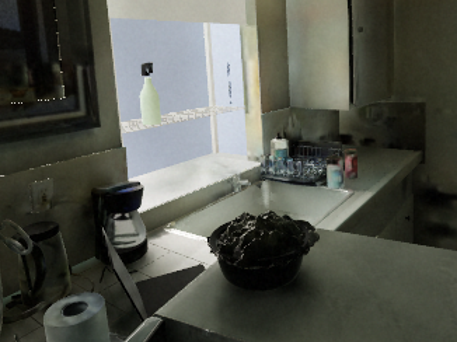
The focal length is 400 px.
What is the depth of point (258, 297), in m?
0.598
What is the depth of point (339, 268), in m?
0.667
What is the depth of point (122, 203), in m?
1.315
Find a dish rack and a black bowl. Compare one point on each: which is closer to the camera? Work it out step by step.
Dish rack: at (304, 178), depth ≈ 200.2 cm
Black bowl: at (239, 248), depth ≈ 60.6 cm
Comparison: 60.6 < 200.2
Closer to the camera: black bowl
